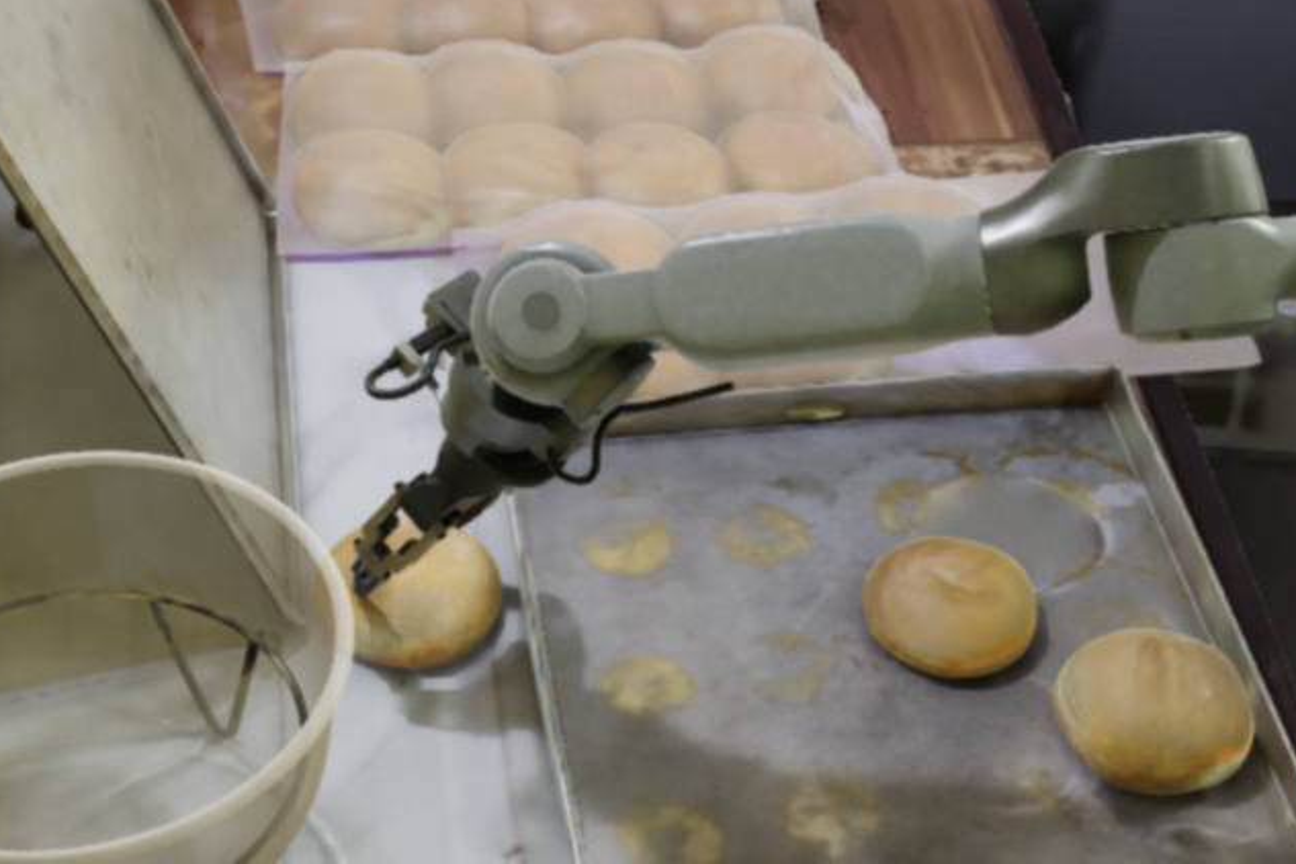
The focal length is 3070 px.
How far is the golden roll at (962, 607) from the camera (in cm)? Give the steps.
Physical size ≈ 11.0 cm
Edge pixels: (864, 607), (1035, 607)
Apparent size = 1035 - 864 = 171 px
Distance = focal length · physical size / apparent size = 3070 · 11.0 / 171 = 197.5 cm
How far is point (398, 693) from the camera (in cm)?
192.5
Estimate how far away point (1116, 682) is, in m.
1.893
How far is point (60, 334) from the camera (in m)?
2.198
